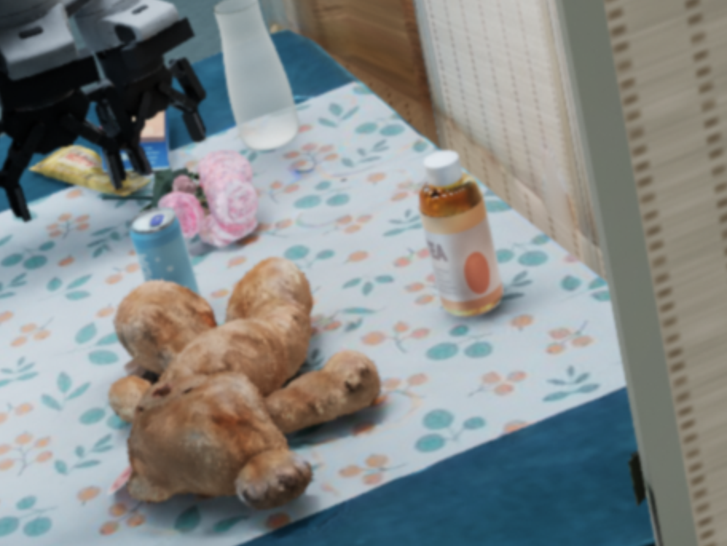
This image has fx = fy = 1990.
Hey, which is nearer the camera, the translucent glass container @ (262, 122) or the spot at pixel (349, 297)?
1. the translucent glass container @ (262, 122)
2. the spot at pixel (349, 297)
2
Hey, which is nearer the camera, the spot at pixel (509, 542) or the spot at pixel (394, 0)?
1. the spot at pixel (509, 542)
2. the spot at pixel (394, 0)
1
Hey, which is nearer the camera, the spot at pixel (298, 201) or the brown teddy bear @ (241, 406)?
1. the spot at pixel (298, 201)
2. the brown teddy bear @ (241, 406)
2
Hey, which is nearer the camera, the spot at pixel (70, 256) or the brown tea bottle @ (463, 283)?
1. the spot at pixel (70, 256)
2. the brown tea bottle @ (463, 283)
2
Distance, the brown tea bottle @ (463, 283) to the translucent glass container @ (262, 122)?
1. 1.9 feet
2. 3.9 feet
1
